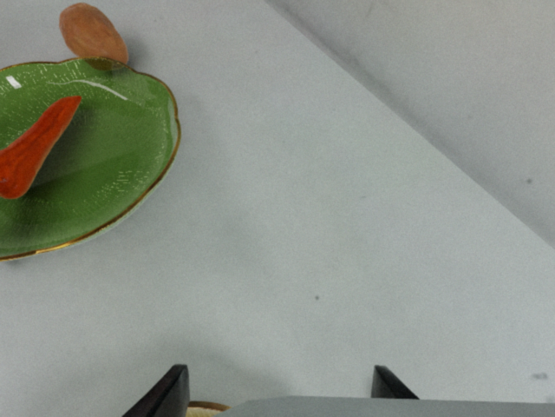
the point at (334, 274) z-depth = 25 cm.
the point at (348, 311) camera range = 24 cm.
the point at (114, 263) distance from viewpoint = 25 cm.
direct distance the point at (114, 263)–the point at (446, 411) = 28 cm.
